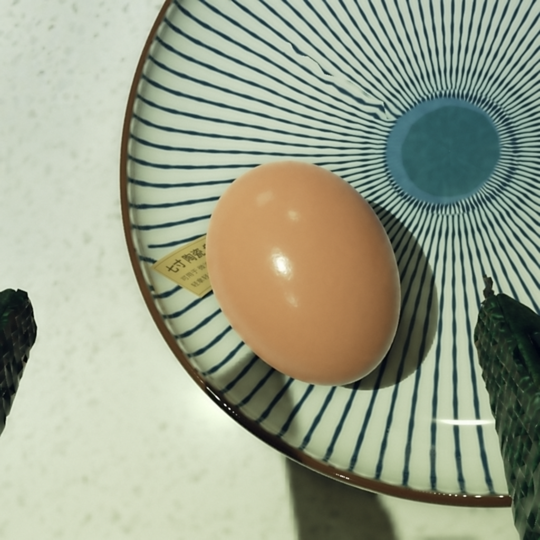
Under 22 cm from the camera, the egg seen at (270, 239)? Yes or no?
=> Yes.
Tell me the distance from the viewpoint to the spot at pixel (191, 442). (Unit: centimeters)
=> 18.7 cm, roughly.
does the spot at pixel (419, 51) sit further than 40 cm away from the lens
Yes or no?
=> No.
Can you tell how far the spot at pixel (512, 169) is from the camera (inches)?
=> 6.7 in.
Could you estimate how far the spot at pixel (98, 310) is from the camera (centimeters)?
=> 20.3 cm.
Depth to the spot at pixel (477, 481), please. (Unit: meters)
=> Around 0.141 m.
